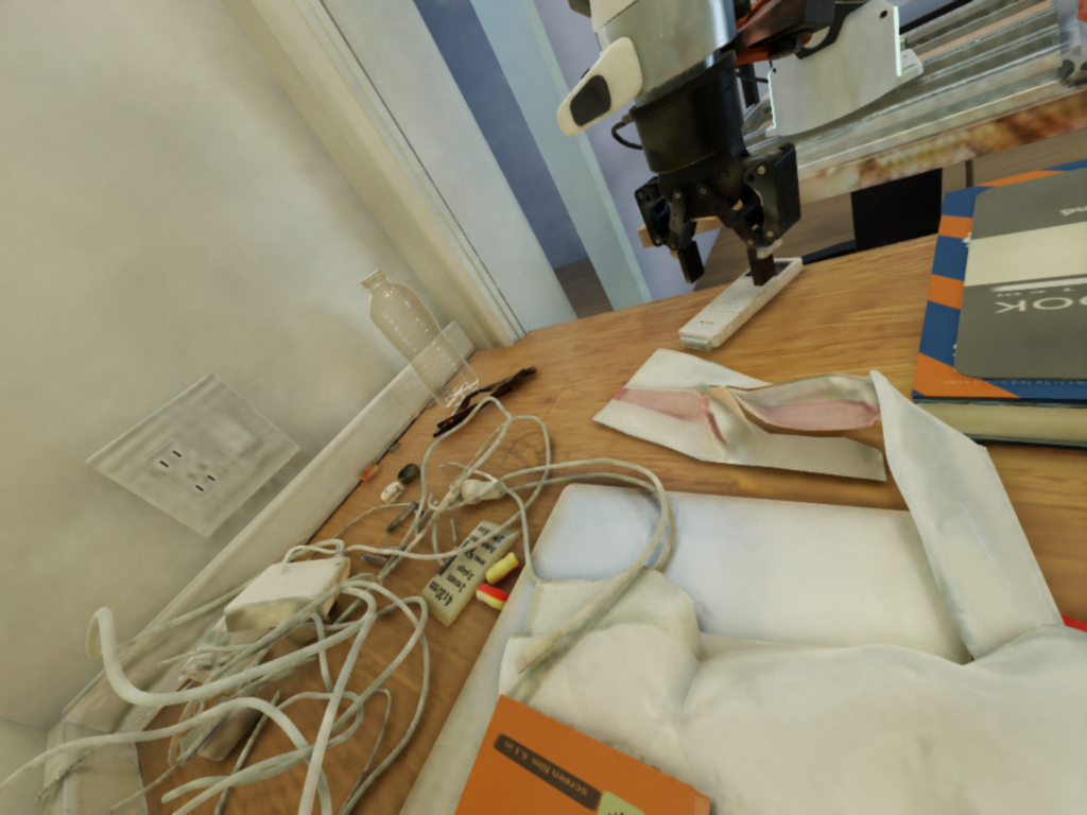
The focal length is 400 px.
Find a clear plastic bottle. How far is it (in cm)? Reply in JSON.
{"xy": [441, 379], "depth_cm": 52.5}
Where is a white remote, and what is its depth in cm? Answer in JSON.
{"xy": [724, 316], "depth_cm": 37.4}
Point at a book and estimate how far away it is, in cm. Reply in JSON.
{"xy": [1055, 425], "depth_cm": 18.2}
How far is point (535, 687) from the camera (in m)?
0.202
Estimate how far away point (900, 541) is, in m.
0.179
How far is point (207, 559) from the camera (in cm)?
41.9
